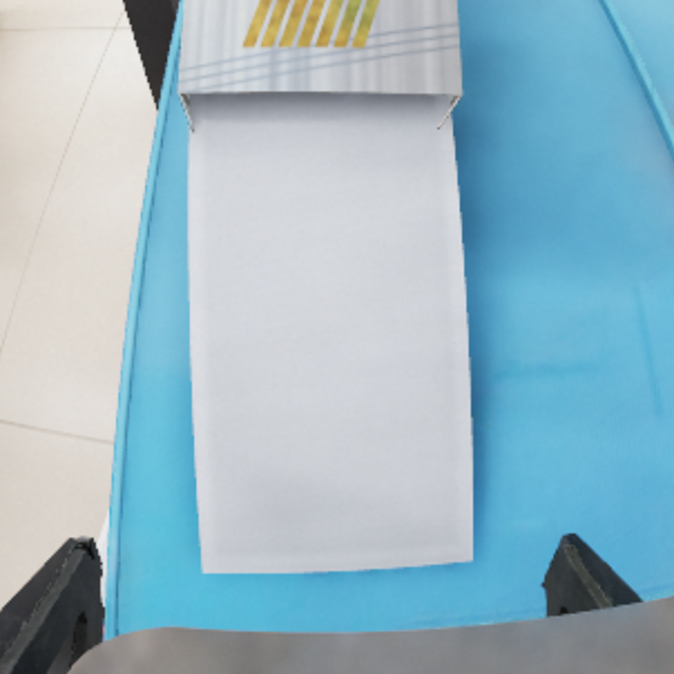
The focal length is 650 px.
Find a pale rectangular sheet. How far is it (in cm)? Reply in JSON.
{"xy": [360, 474], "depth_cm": 17.0}
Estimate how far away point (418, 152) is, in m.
0.183
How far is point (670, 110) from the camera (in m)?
0.247
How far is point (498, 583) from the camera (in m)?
0.165
